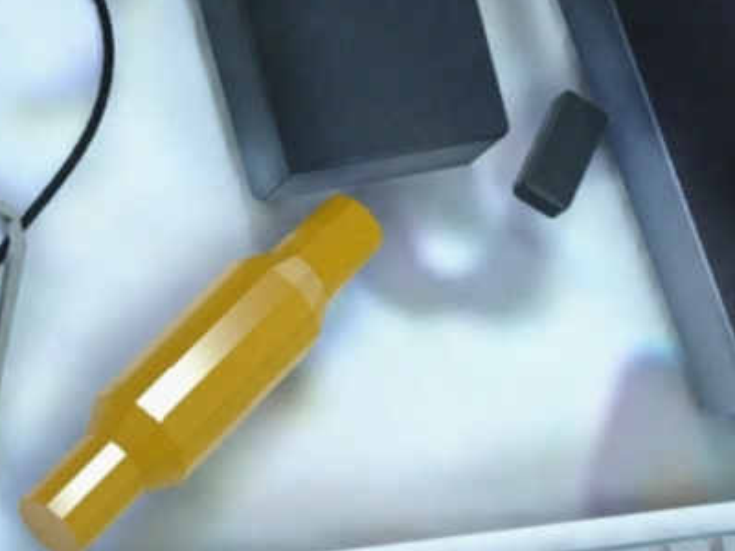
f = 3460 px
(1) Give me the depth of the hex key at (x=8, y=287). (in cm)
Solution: Depth: 103.5 centimeters.
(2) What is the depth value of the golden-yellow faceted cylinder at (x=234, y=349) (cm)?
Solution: It's roughly 102.3 centimeters from the lens.
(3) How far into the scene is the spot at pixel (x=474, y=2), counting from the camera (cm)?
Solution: It's about 110.4 centimeters away.
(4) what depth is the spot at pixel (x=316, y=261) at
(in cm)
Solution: Maybe 105.0 centimeters.
